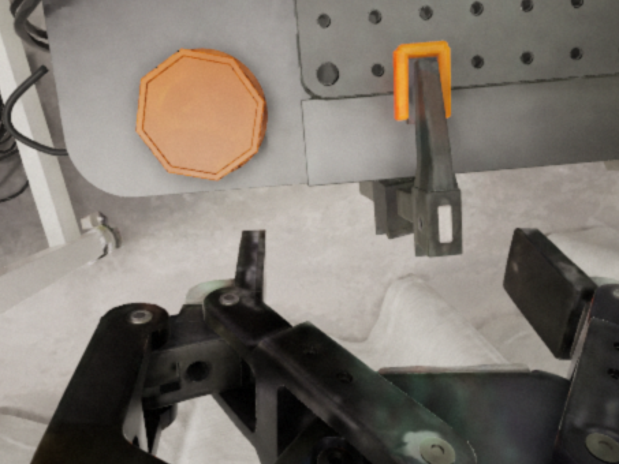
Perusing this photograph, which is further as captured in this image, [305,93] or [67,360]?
[67,360]

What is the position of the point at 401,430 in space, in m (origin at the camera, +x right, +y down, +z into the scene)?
(0.014, 0.030, 0.078)

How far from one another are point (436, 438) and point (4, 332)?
1309mm

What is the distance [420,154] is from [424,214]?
3.2cm

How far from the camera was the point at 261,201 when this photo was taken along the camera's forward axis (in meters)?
1.148

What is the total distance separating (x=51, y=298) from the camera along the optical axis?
3.802 ft

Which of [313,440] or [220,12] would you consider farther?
[220,12]

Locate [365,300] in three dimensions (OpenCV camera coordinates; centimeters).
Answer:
(12.6, 15.7, 119.5)

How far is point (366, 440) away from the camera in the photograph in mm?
77

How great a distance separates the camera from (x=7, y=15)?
3.024 feet

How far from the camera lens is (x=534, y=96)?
290mm

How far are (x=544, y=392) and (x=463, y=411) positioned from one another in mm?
17

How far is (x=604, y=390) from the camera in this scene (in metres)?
0.086

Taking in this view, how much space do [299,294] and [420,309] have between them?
316 mm

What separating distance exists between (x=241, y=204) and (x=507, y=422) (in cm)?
107.7

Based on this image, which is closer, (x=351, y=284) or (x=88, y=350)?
(x=88, y=350)

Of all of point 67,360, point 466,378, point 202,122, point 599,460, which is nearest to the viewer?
point 599,460

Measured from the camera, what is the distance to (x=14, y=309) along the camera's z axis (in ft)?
3.801

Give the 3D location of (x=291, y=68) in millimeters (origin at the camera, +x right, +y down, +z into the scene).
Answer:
(-10, -87, 284)

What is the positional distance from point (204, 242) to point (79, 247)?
277 millimetres

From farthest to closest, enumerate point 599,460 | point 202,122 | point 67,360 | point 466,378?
point 67,360, point 202,122, point 466,378, point 599,460

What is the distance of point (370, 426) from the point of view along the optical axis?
0.257 feet

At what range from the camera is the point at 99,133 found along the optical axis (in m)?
0.284
